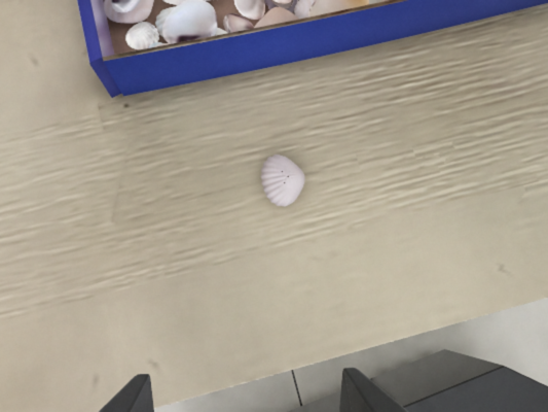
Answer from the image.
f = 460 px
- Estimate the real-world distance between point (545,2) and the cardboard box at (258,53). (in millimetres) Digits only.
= 177
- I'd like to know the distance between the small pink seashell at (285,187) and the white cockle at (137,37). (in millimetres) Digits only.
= 117
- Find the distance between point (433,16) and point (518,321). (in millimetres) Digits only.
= 926
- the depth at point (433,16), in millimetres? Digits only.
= 253
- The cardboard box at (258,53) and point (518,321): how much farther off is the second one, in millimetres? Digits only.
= 755
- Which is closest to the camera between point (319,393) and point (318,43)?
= point (318,43)
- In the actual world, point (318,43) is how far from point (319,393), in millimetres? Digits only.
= 836
